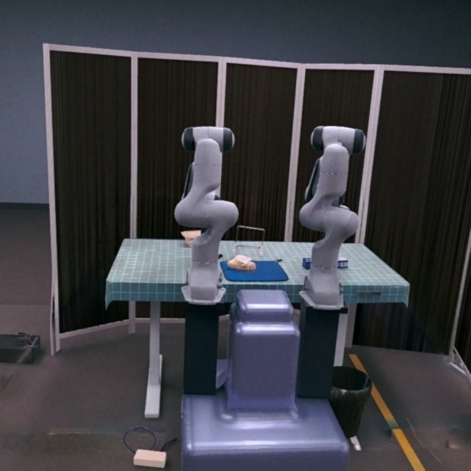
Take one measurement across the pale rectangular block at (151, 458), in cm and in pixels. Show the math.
True size ≈ 13.5 cm
Opposite edges: (134, 456), (165, 460)
Size in the image = √((165 − 134)² + (460 − 456)²) = 31 px
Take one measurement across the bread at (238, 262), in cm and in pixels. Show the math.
True size ≈ 14.6 cm
Opposite edges: (227, 260), (256, 266)
Size in the image = √((256 − 227)² + (266 − 260)²) = 30 px
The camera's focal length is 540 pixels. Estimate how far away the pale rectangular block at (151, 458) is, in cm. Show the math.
Distance from the camera = focal length × true size ÷ size in the image = 540 × 13.5 ÷ 31 = 235.2 cm
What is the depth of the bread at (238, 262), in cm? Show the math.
Distance from the camera = focal length × true size ÷ size in the image = 540 × 14.6 ÷ 30 = 262.8 cm
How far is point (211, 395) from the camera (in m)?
2.32
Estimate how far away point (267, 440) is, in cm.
205.0
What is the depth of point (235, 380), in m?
2.12
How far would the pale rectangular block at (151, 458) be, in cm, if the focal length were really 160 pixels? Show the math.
Distance from the camera = focal length × true size ÷ size in the image = 160 × 13.5 ÷ 31 = 69.7 cm
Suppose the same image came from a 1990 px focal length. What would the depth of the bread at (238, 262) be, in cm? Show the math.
Distance from the camera = focal length × true size ÷ size in the image = 1990 × 14.6 ÷ 30 = 968.5 cm
